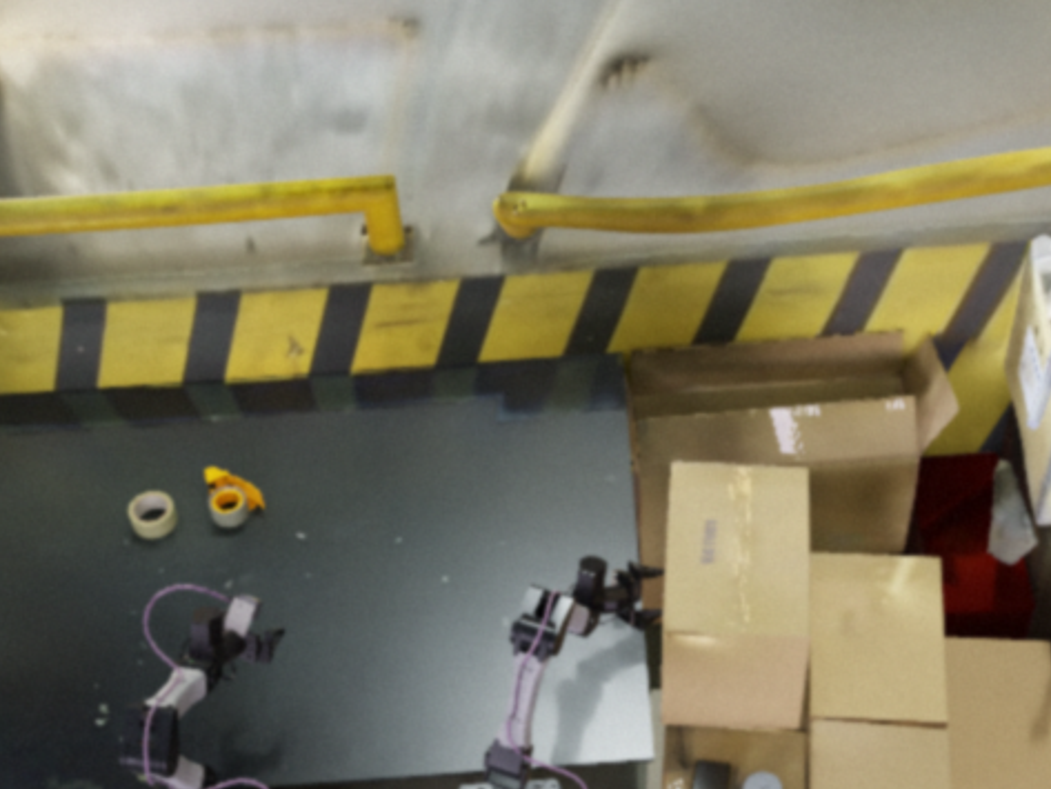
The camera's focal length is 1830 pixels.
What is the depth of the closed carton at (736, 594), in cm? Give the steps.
Physical span ≈ 54.9 cm
Edges: (734, 726), (739, 465)
Span in the image = √((739 - 734)² + (726 - 465)²) = 261 px
Distance = focal length · physical span / span in the image = 1830 · 54.9 / 261 = 384.9 cm
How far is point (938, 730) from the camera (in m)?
3.818
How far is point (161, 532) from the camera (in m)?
4.140
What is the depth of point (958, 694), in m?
4.264
